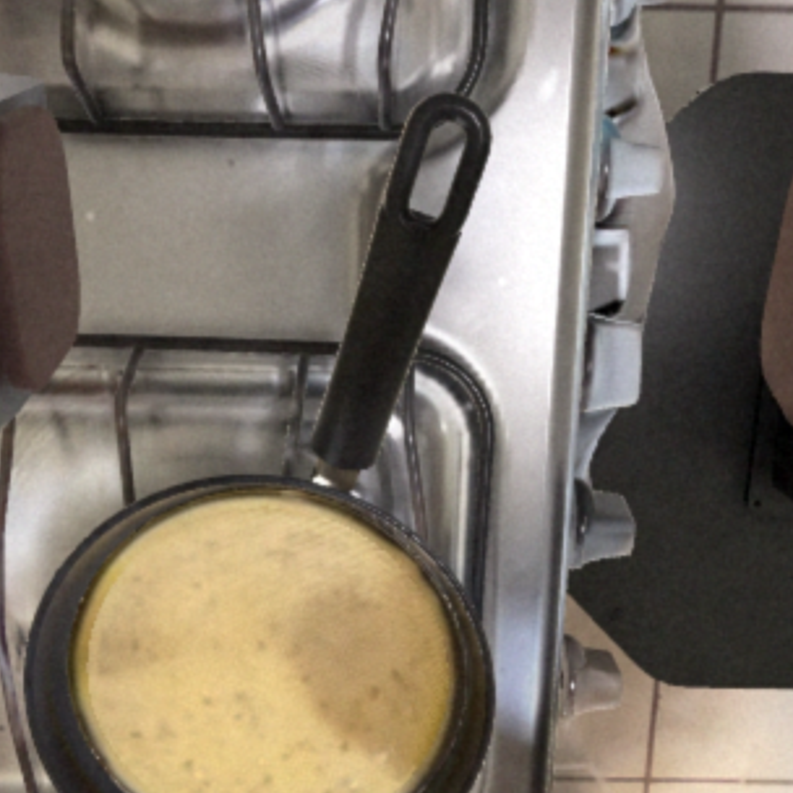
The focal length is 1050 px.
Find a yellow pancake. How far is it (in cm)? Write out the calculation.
Pixel: (230, 684)
Opposite edges: (68, 669), (466, 669)
Size in pixels = 466 - 68 = 398 px
Actual size ≈ 12.2 cm
Distance from the camera = focal length · actual size / size in pixels = 1050 · 12.2 / 398 = 32.2 cm
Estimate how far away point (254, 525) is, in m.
0.309
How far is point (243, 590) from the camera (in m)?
0.315
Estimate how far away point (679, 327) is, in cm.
86.1
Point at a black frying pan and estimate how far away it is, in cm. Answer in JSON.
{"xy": [369, 350], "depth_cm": 25.3}
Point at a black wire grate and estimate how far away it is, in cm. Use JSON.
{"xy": [290, 134], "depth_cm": 31.6}
